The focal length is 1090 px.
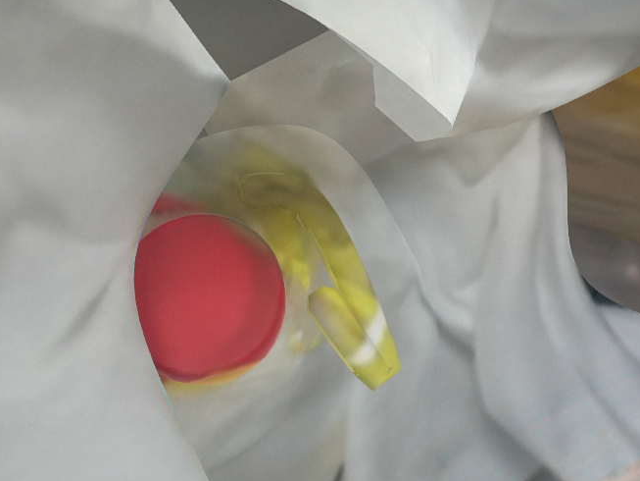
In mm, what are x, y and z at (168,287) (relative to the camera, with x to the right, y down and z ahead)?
(-36, 11, 262)

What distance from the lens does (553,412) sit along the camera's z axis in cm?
38.0

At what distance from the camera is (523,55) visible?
21.3 centimetres

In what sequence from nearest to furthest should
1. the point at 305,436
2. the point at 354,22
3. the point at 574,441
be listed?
the point at 354,22, the point at 305,436, the point at 574,441

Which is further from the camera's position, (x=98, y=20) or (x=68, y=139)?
(x=68, y=139)

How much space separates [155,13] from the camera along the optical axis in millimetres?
186

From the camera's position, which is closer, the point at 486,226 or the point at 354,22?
the point at 354,22

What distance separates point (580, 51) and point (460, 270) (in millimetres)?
145

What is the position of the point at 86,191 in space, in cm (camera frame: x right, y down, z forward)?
(-4.6, -1.0, 21.7)

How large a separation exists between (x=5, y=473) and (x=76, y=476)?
15mm

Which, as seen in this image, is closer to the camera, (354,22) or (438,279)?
(354,22)

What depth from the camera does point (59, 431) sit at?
24.1 cm

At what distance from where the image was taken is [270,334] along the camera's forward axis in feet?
0.848

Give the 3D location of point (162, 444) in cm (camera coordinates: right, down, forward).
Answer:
(-3.5, 4.5, 24.2)

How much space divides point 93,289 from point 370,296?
70 millimetres

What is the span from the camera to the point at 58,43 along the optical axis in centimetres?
18.1

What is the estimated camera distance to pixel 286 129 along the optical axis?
307 millimetres

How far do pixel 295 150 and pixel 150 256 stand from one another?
58mm

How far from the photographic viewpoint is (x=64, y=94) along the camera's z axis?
19.0 cm

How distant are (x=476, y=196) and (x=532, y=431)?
0.300 ft

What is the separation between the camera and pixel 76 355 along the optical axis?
0.242m

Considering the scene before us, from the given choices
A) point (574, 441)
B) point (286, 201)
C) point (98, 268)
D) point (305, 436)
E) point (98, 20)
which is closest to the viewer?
point (98, 20)
